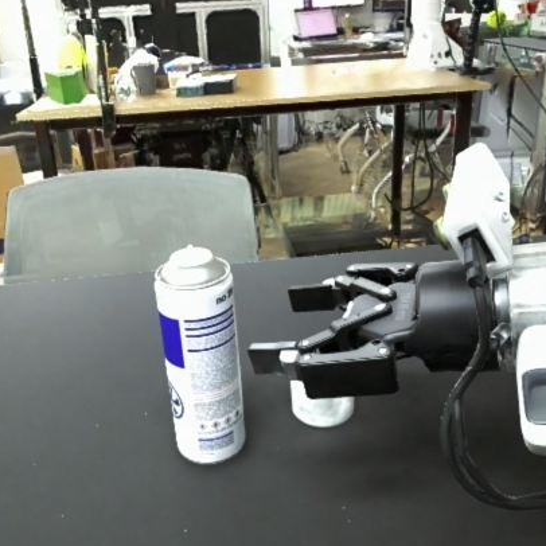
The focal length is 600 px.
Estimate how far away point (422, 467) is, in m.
0.492
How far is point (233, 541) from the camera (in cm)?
43.7
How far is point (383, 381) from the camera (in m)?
0.363
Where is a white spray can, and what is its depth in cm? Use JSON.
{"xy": [202, 392], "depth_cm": 47.3}
